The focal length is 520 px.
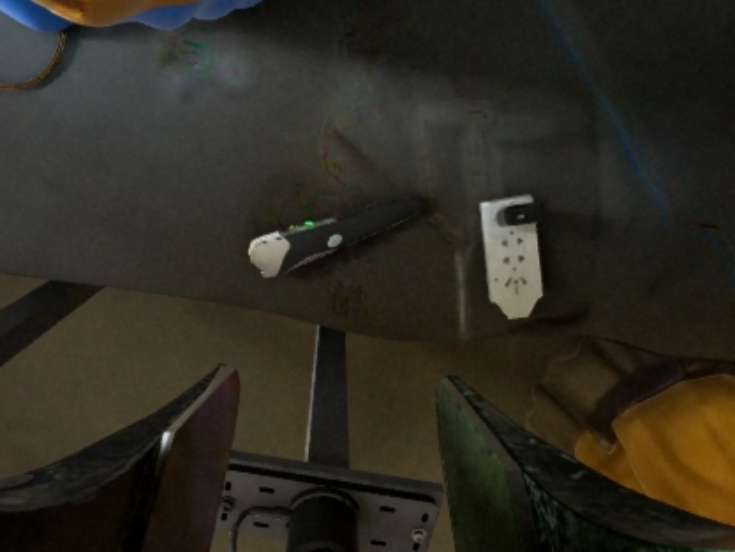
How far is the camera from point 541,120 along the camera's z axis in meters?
0.497

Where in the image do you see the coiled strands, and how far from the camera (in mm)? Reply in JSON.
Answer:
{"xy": [50, 66], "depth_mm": 450}

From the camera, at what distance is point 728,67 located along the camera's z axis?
495 millimetres

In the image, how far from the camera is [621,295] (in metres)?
0.562

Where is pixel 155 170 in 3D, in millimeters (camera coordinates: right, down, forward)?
(-211, -103, 494)

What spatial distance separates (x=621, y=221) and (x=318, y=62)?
1.063 ft

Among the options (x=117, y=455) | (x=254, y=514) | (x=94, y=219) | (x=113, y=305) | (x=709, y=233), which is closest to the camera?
(x=117, y=455)

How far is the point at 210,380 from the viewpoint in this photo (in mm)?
126

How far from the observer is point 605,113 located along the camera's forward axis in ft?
1.634

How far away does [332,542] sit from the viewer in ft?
1.299

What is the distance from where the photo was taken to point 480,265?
54.1 centimetres

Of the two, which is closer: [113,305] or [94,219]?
[94,219]

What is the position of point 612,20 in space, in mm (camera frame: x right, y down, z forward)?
(209, -221, 482)

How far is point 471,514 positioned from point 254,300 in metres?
0.477

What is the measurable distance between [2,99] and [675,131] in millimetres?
627

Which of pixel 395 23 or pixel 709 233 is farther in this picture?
pixel 709 233

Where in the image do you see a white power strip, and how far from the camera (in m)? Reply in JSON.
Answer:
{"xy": [520, 284], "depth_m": 0.528}

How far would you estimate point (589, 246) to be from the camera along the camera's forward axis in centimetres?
53.6

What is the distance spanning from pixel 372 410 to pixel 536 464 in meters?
1.085
